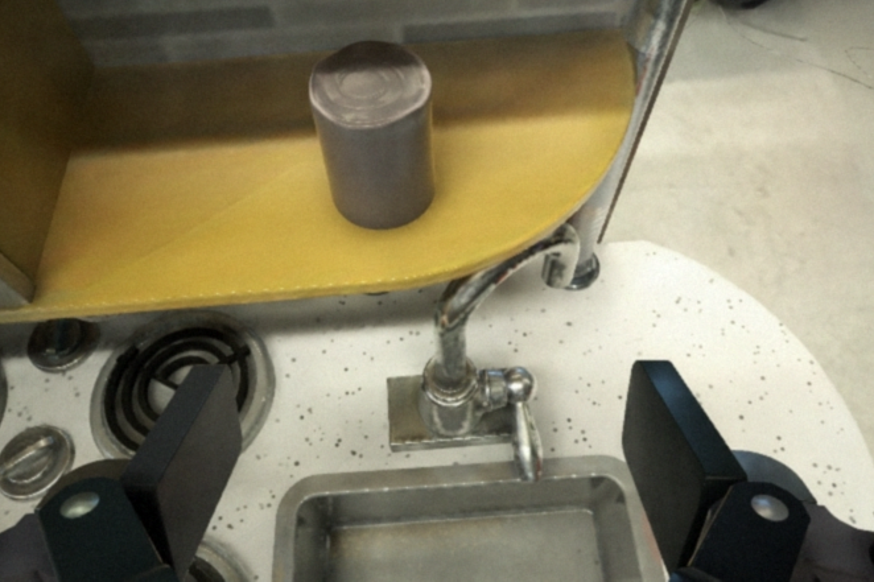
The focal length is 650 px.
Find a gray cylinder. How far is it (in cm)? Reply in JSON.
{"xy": [395, 95], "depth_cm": 22.2}
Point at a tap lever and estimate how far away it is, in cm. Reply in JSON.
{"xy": [515, 389], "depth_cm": 43.6}
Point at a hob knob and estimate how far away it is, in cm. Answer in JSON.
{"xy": [33, 466], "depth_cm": 45.6}
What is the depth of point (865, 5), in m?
1.54
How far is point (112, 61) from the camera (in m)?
0.32
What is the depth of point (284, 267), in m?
0.26
